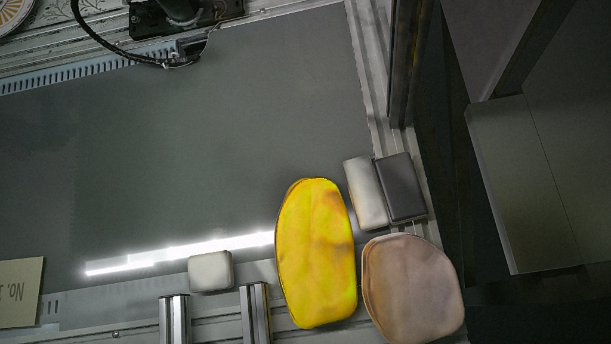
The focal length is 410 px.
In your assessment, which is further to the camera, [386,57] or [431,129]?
[431,129]

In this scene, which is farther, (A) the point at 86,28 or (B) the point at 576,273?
(A) the point at 86,28

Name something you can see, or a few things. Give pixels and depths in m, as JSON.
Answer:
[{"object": "brownish-pink pouch", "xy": [428, 312], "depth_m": 0.463}, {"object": "small white box", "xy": [207, 268], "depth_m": 0.531}, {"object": "dark grey case", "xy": [394, 172], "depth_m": 0.532}]

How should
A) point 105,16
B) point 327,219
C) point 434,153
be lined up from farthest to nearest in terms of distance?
point 434,153 > point 105,16 > point 327,219

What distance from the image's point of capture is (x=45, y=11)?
2.480 feet

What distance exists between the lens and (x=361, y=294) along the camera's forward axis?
51.4cm

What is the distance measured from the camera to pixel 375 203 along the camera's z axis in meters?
0.526

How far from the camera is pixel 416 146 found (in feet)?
1.842

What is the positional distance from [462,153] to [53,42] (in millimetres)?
800

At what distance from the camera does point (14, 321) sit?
571 millimetres

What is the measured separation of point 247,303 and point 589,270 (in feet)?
1.331

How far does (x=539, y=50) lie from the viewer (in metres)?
0.472

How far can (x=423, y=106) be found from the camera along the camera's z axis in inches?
46.37

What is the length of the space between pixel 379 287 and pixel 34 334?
47.5 centimetres

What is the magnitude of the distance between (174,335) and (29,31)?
61.8 cm

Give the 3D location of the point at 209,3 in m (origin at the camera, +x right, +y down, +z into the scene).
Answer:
(-0.158, -0.278, 0.678)

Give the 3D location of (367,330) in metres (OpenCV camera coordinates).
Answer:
(0.075, 0.192, 0.499)

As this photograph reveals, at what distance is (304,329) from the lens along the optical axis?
52.0 centimetres
